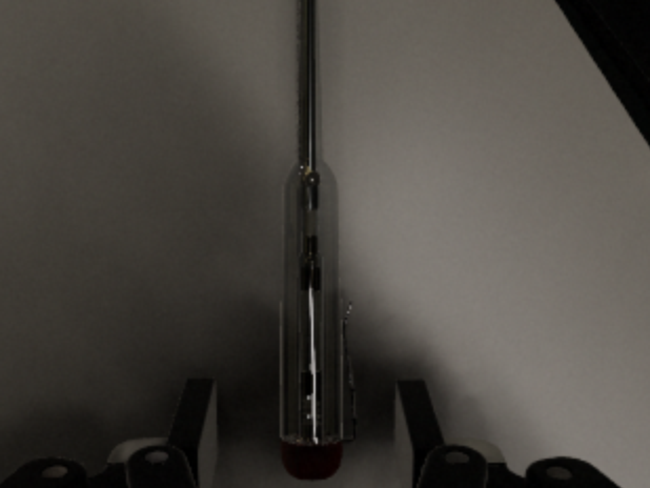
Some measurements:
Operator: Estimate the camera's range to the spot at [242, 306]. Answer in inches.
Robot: ~8.6 in
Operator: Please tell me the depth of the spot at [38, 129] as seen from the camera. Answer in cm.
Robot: ~21.7 cm
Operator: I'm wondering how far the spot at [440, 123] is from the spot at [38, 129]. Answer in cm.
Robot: ~10.4 cm
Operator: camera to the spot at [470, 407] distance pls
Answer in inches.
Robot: ~8.7 in
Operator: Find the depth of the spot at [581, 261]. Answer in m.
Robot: ~0.223 m
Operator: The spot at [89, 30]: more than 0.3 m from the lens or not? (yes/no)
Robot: No
